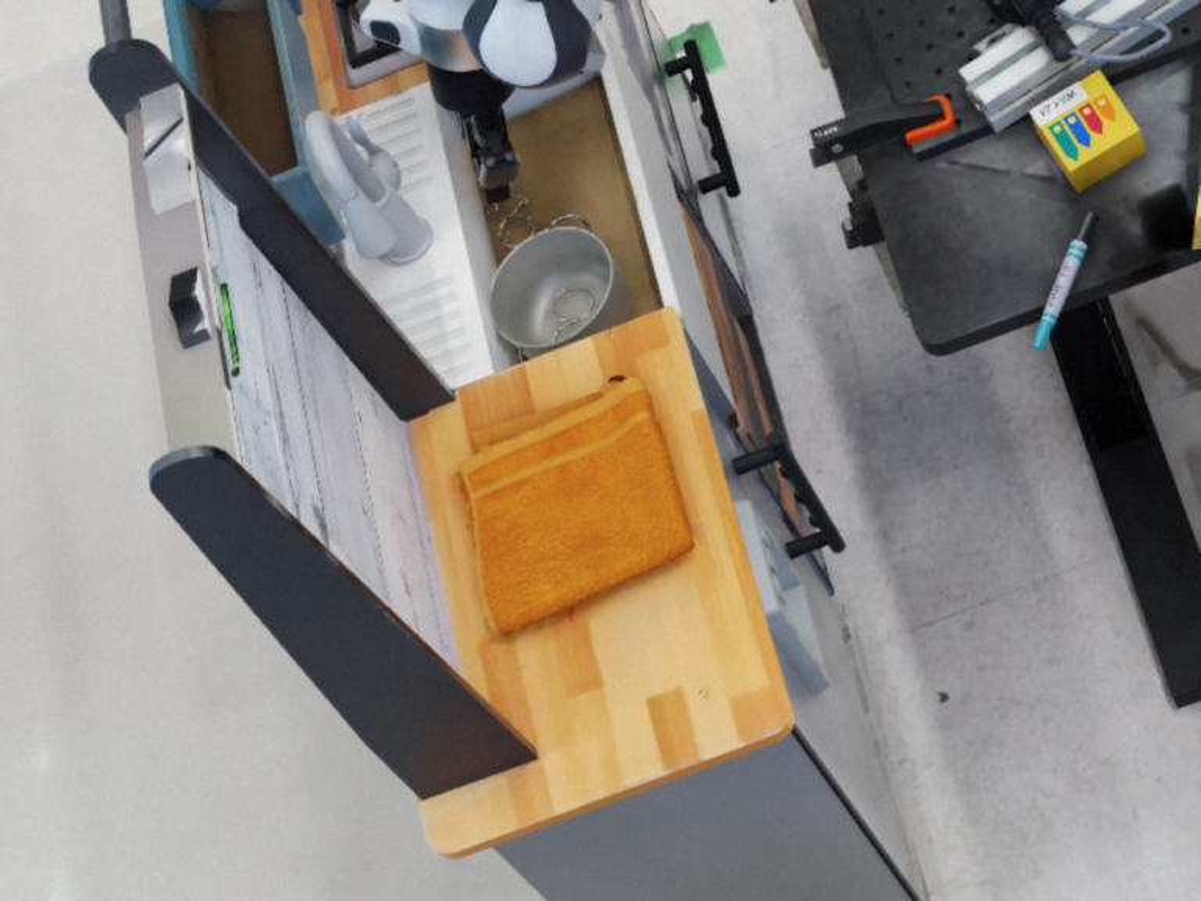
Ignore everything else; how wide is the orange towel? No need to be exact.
Roughly 0.2 metres.

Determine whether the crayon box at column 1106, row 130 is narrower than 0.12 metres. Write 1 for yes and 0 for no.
1

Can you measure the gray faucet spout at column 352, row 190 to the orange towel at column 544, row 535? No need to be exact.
0.3 metres

